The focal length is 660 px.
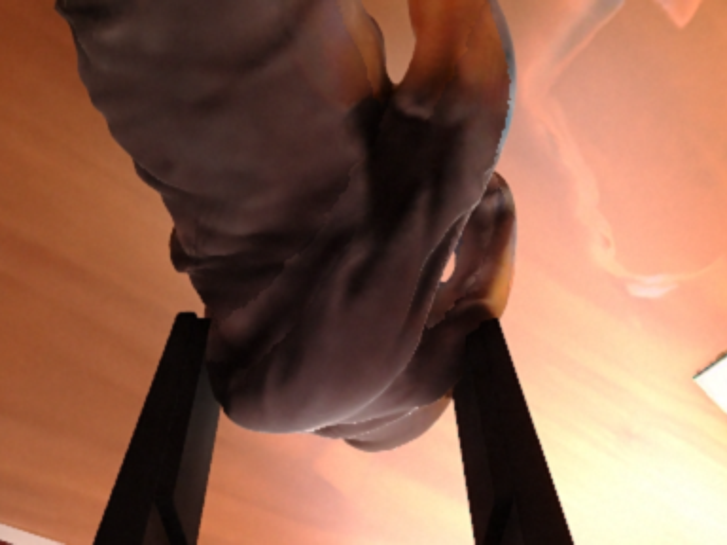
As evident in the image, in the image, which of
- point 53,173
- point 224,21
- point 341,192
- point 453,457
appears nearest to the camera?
point 224,21

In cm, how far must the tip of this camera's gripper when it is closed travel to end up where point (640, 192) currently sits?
14.8

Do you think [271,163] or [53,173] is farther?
[53,173]

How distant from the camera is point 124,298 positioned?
217 mm

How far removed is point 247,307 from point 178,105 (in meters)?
0.038

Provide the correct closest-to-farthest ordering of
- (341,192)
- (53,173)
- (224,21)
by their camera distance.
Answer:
(224,21), (341,192), (53,173)

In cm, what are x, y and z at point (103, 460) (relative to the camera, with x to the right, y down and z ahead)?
(-10.1, 7.3, 25.2)

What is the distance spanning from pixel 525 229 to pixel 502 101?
129 mm

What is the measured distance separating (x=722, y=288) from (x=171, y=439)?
0.782 ft

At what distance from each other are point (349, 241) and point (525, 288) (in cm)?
15.1

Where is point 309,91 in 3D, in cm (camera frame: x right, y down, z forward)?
(-0.8, -2.8, 10.3)

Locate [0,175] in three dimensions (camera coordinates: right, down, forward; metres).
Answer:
(-0.105, -0.028, 0.189)

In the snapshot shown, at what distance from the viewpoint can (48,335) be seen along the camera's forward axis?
0.718 feet

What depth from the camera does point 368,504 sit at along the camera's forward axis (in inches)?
11.64

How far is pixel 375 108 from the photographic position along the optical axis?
0.114 m

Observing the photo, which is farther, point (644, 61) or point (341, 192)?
point (644, 61)

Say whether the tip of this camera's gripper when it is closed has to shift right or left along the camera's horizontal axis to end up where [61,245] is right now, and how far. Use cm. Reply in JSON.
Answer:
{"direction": "left", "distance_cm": 8.9}

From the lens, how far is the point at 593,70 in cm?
20.9

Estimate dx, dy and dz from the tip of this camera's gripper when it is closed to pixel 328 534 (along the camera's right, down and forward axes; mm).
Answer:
(-10, 103, 159)

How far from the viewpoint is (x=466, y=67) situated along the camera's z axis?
0.356ft

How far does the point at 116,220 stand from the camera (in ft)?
0.665

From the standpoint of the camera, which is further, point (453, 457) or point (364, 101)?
point (453, 457)

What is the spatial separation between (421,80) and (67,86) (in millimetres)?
116

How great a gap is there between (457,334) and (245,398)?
0.043 meters

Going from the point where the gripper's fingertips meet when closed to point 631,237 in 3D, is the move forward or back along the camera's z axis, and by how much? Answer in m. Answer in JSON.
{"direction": "forward", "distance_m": 0.104}

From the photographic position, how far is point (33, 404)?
0.761ft

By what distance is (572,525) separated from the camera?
335 mm
